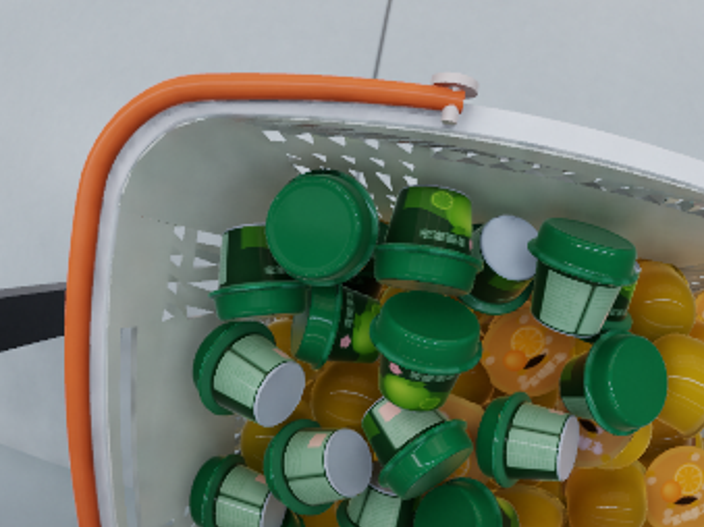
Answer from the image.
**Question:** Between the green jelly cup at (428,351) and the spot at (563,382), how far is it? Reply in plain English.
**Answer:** I get 98 millimetres.

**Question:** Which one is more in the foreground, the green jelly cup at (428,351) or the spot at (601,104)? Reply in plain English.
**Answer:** Pretty sure it's the green jelly cup at (428,351).

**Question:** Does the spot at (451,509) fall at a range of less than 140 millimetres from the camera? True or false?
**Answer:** false

